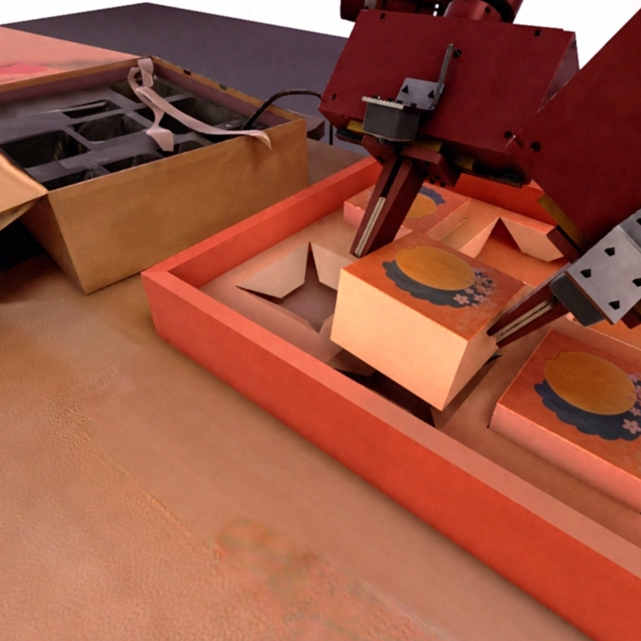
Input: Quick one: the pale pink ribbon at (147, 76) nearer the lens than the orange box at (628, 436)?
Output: no
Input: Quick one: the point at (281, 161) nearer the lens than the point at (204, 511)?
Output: no
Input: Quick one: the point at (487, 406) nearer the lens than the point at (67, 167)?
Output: yes
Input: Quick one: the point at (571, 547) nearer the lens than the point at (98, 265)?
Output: yes
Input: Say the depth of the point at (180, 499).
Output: 30.2 cm
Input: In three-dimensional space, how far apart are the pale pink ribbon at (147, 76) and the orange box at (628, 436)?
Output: 66.8 cm
